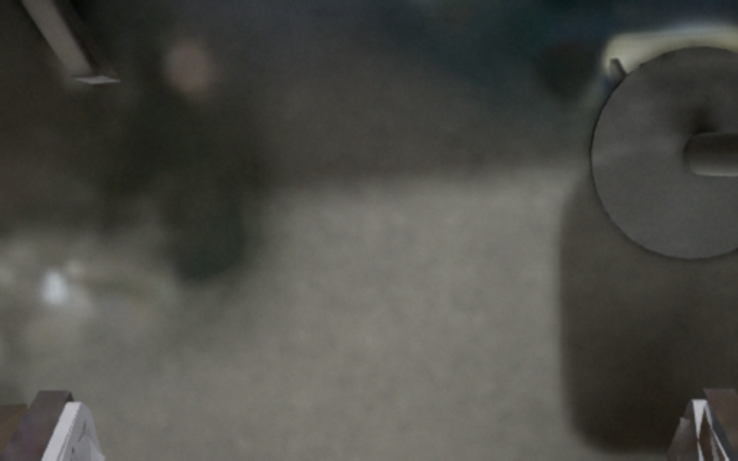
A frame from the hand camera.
The range from the camera to the spot at pixel (702, 95) is 89.2 cm.
The depth of the spot at pixel (642, 218) is 91.2 cm.
Measured from the camera, the spot at pixel (721, 232) is 91.4 cm away.
In camera coordinates, the spot at pixel (611, 123) has a depth of 90.3 cm.
Of the spot at pixel (69, 454) and the spot at pixel (691, 252), the one nearer the lens is the spot at pixel (69, 454).
The z-distance from the camera to the spot at pixel (51, 431) is 9.5 cm.
